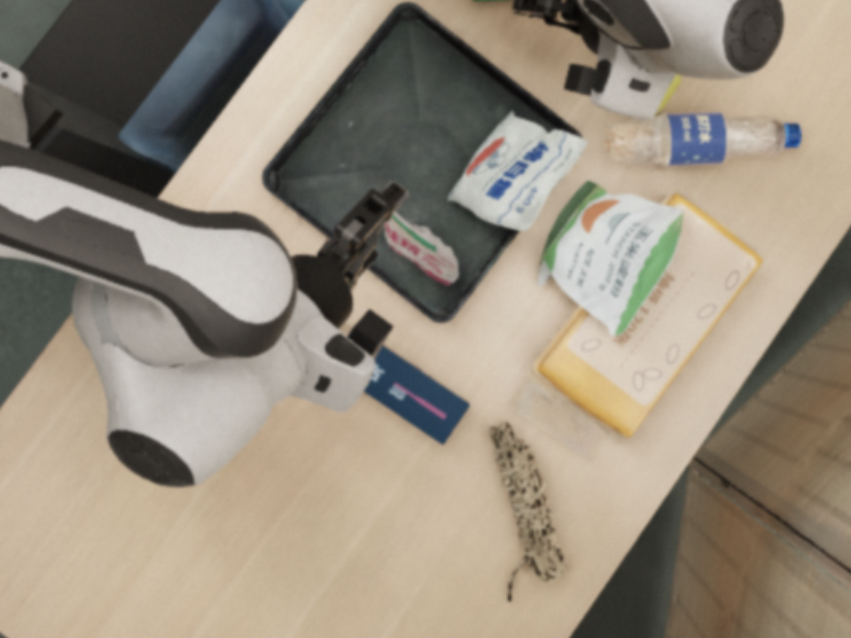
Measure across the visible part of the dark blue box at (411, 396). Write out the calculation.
Physical size ~ 5.7 cm
Opposite edges: (399, 415), (427, 373)
Apparent size = sqrt((427 - 399)**2 + (415 - 373)**2) = 50 px
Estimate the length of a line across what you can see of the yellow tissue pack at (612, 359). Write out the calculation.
Physical size ~ 31.4 cm
Opposite edges: (554, 437), (718, 219)
Apparent size = sqrt((718 - 554)**2 + (437 - 219)**2) = 273 px
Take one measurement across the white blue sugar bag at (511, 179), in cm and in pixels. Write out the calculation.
Physical size ~ 12.6 cm
Opposite edges: (485, 221), (544, 128)
Apparent size = sqrt((544 - 485)**2 + (221 - 128)**2) = 110 px
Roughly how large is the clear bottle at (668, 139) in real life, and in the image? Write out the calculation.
Physical size ~ 20.9 cm
Opposite edges: (604, 142), (784, 135)
Apparent size = sqrt((784 - 604)**2 + (142 - 135)**2) = 180 px
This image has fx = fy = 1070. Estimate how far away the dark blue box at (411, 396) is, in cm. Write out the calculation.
Depth = focal length * physical size / apparent size = 1070 * 5.7 / 50 = 122.0 cm
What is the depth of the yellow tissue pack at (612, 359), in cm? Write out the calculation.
Depth = focal length * physical size / apparent size = 1070 * 31.4 / 273 = 123.1 cm
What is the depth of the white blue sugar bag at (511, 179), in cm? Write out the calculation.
Depth = focal length * physical size / apparent size = 1070 * 12.6 / 110 = 122.6 cm
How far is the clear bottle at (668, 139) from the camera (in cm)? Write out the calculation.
Depth = focal length * physical size / apparent size = 1070 * 20.9 / 180 = 124.2 cm
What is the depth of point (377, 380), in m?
1.225
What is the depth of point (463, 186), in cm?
122.0
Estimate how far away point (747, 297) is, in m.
1.286
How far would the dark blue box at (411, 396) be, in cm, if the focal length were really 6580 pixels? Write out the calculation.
Depth = focal length * physical size / apparent size = 6580 * 5.7 / 50 = 750.1 cm
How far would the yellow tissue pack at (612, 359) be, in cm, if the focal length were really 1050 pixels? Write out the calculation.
Depth = focal length * physical size / apparent size = 1050 * 31.4 / 273 = 120.8 cm
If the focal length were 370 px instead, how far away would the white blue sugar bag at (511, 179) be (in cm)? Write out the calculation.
Depth = focal length * physical size / apparent size = 370 * 12.6 / 110 = 42.4 cm
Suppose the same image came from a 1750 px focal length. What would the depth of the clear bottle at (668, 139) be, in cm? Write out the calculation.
Depth = focal length * physical size / apparent size = 1750 * 20.9 / 180 = 203.2 cm
